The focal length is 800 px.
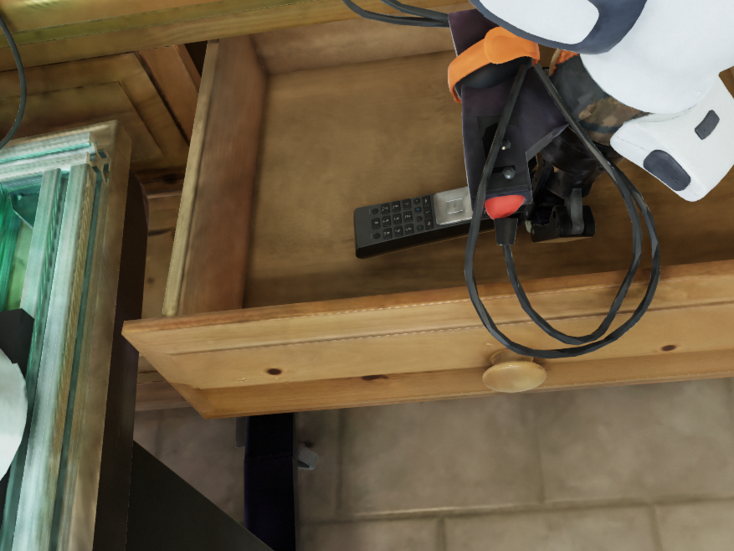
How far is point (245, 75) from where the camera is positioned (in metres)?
0.801

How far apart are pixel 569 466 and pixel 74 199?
34.25 inches

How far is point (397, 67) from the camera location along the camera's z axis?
0.844 metres

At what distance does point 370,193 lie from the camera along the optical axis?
2.493 feet

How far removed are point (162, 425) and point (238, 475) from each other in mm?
171

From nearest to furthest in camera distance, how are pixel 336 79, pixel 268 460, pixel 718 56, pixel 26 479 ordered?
pixel 718 56 < pixel 26 479 < pixel 336 79 < pixel 268 460

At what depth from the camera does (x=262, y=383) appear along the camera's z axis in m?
0.611

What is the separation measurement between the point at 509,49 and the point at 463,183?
0.856ft

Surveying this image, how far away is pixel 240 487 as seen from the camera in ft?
4.233

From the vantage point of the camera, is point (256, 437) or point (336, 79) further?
point (256, 437)

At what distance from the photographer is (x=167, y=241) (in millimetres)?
969

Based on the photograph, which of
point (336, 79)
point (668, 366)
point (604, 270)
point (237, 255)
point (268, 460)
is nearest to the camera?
point (668, 366)

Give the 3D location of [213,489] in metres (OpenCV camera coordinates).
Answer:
(-0.249, 0.346, 1.298)

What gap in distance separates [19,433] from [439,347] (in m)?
0.276

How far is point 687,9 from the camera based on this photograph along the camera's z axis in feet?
1.228

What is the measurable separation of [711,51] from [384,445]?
0.978 metres

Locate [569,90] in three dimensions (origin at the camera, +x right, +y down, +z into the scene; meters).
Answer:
(0.122, -0.111, 0.474)

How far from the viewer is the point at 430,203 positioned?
68.6 centimetres

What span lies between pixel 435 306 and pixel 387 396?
13.5cm

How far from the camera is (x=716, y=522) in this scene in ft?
3.684

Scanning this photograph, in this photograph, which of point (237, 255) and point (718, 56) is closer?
point (718, 56)

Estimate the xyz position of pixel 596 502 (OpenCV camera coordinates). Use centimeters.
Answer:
(34.0, 33.6, 117.0)

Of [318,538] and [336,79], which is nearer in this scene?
[336,79]
